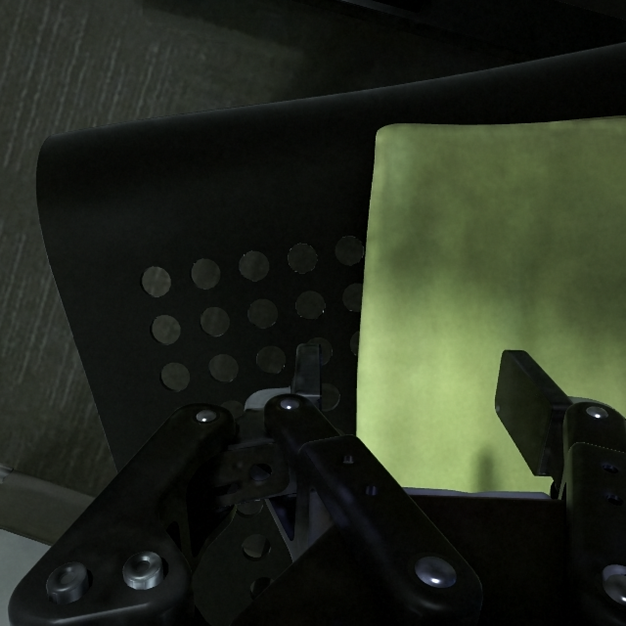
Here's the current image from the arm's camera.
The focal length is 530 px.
Input: Which of pixel <526, 398> and pixel <176, 481> is the camera farther from? Reply in plain English.
Output: Probably pixel <526, 398>.
Input: Which of pixel <605, 40> and pixel <248, 108> is the camera farther from? Reply in plain English.
Output: Probably pixel <605, 40>.
Input: Which of pixel <544, 519> and pixel <7, 584> is the camera farther from? Reply in plain English.
Output: Probably pixel <7, 584>.
Input: I'd like the distance from the camera to pixel <332, 226>. Round it. Reply in plain English.
Output: The camera is 24 cm from pixel <332, 226>.
Input: I'm wondering how far pixel <544, 519> is from pixel <526, 398>. Round it. Reply in plain English.
Output: Roughly 6 cm in a straight line.
Input: Using depth, how far is pixel <248, 108> from pixel <176, 481>? Round it. Reply in plain English.
Output: It comes to 23 cm.
